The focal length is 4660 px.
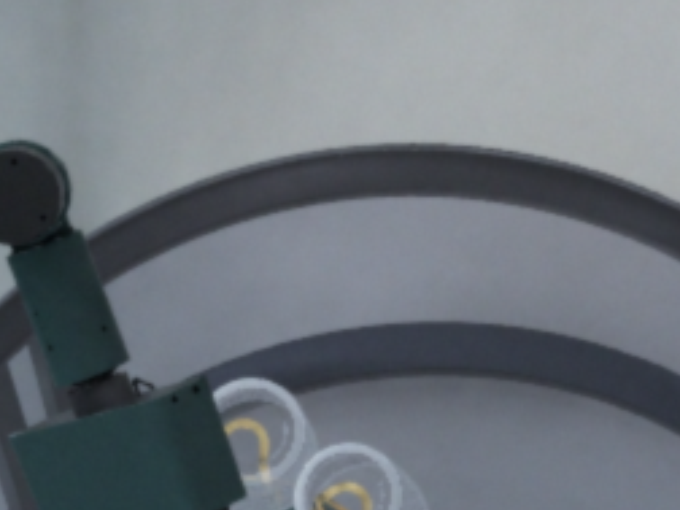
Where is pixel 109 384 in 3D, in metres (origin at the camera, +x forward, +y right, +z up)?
(2.698, -0.133, -0.075)

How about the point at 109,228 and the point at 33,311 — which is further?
the point at 109,228

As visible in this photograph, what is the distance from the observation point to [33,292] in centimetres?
269.2

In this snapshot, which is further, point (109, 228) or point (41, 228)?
point (109, 228)

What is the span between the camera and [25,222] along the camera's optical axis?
2.619m

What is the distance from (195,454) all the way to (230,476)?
27mm

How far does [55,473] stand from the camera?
2.735 meters

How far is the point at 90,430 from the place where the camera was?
106.10 inches

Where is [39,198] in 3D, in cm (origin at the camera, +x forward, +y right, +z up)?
(261.8, -16.9, 3.2)

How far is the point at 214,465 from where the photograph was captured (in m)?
2.661

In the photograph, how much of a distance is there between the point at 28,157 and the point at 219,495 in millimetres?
223

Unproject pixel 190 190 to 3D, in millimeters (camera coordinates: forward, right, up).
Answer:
(3093, -99, 43)

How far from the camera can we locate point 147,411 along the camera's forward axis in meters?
2.649

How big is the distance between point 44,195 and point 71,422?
15.7 centimetres

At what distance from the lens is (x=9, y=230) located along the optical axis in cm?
262.0

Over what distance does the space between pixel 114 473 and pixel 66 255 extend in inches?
5.09

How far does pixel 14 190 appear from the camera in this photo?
261.8cm

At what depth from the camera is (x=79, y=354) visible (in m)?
2.690

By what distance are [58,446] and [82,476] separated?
0.024 meters

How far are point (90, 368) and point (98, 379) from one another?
0.016 metres
